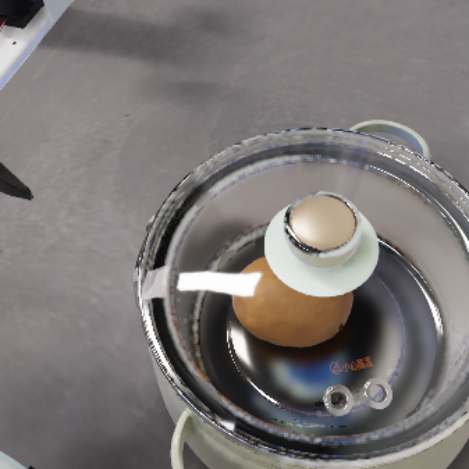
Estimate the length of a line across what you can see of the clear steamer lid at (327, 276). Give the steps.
True span ≈ 22.8 cm
Endpoints: (327, 128), (327, 467)
Apparent span = 467 - 128 = 339 px
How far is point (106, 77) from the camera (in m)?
0.74
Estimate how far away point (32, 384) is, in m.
0.51
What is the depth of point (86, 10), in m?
0.83
